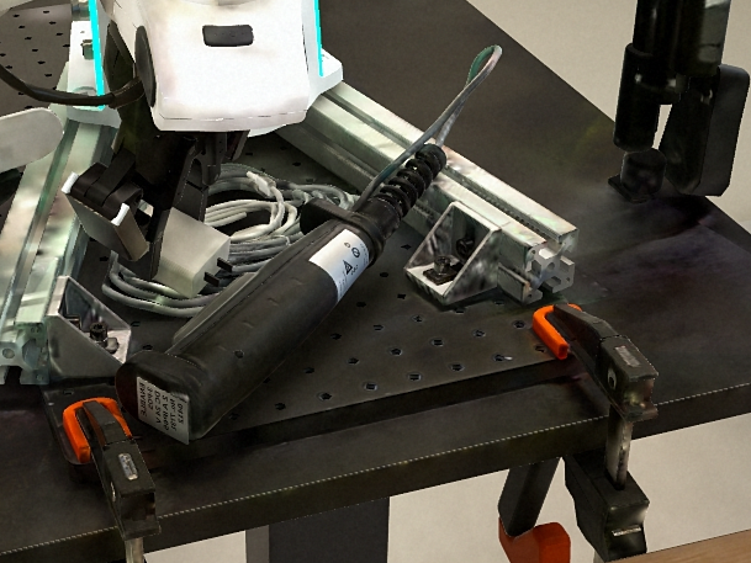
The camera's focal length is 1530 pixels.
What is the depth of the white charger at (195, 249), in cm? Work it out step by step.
Physical span ≈ 4.0 cm
Endpoints: (174, 290), (209, 225)
Apparent span = √((209 - 174)² + (290 - 225)²) = 74 px
Depth = focal length · physical span / apparent span = 1530 · 4.0 / 74 = 82.7 cm
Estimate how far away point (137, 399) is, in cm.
76.9
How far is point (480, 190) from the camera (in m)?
0.920
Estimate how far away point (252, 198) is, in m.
0.989
